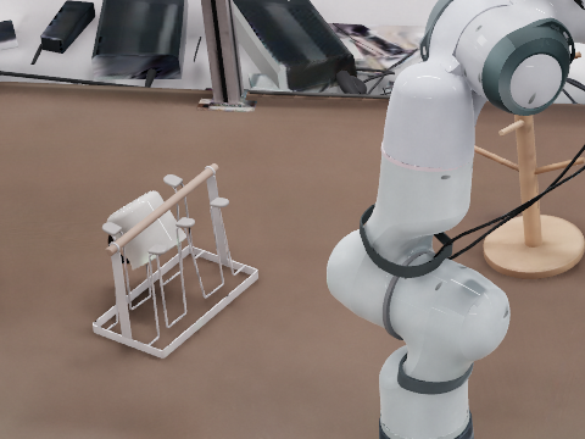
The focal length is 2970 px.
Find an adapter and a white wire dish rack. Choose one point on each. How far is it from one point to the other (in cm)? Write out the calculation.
Adapter: pixel (61, 27), depth ~ 492.6 cm
White wire dish rack: pixel (116, 260), depth ~ 412.2 cm
Offset across the image ~ 41.0 cm
Depth offset = 492.6 - 412.2 = 80.4 cm
Total distance = sqrt(offset across the image**2 + depth offset**2) = sqrt(41.0**2 + 80.4**2) = 90.3 cm
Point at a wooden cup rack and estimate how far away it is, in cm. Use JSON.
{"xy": [536, 253], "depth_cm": 429.2}
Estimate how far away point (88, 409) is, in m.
4.09
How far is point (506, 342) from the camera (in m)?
4.14
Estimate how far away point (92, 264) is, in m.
4.38
